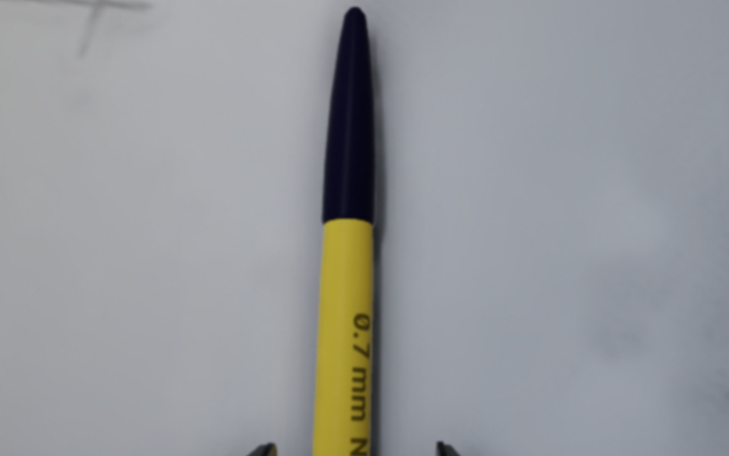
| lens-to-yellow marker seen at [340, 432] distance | 5 inches |
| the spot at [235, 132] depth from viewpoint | 6 inches |
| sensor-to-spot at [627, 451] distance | 5 inches |
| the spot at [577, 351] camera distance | 5 inches |
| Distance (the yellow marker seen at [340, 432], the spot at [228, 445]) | 1 inch |
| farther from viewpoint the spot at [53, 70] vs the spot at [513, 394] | the spot at [53, 70] |
